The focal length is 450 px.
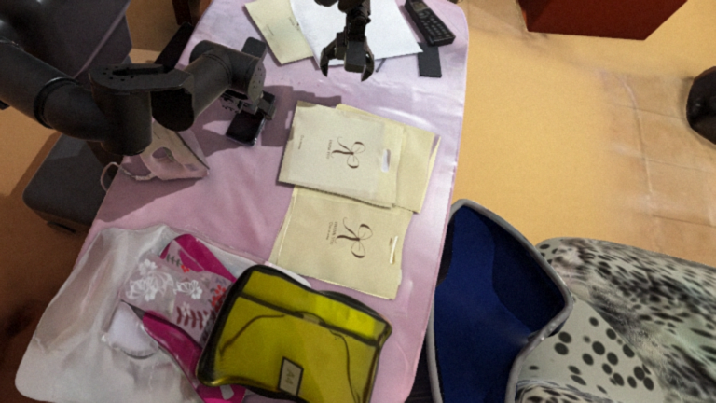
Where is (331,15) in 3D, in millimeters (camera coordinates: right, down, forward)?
(-84, -589, 1423)

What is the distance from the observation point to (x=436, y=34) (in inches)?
57.05

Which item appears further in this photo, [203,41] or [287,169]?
[287,169]

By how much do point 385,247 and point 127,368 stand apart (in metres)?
0.637

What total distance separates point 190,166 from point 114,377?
476mm

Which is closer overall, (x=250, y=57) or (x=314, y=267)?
(x=250, y=57)

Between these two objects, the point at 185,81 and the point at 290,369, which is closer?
the point at 185,81

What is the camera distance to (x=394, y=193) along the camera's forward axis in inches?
47.84

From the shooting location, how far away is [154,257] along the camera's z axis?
3.328 feet

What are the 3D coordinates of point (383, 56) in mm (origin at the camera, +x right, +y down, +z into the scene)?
(80, -452, 1401)

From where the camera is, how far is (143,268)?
0.993 meters

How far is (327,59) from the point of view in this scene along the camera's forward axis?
1.185 metres

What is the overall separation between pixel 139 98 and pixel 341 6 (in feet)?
1.895

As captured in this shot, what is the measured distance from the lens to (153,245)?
1032 millimetres

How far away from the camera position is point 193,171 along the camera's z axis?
1.093 meters

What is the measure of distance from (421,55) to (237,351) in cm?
103.1

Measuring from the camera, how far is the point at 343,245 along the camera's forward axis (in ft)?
3.740
